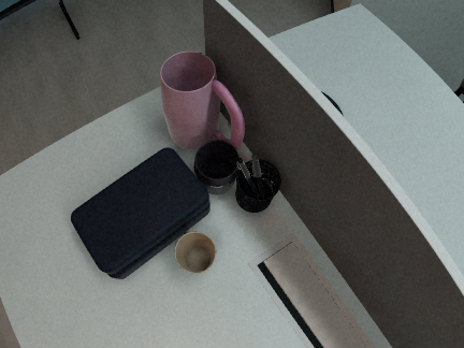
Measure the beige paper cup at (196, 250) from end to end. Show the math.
True span: about 7.9 cm
Edge pixels: (180, 267), (210, 237)
Apparent span = sqrt((210 - 180)^2 + (267 - 237)^2) = 42 px
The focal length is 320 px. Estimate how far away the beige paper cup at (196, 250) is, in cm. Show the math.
Distance = focal length * true span / apparent span = 320 * 7.9 / 42 = 60.2 cm
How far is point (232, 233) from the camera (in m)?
0.66
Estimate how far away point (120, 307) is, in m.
0.58
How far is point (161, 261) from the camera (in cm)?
62.6
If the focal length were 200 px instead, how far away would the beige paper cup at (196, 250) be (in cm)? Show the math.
Distance = focal length * true span / apparent span = 200 * 7.9 / 42 = 37.6 cm
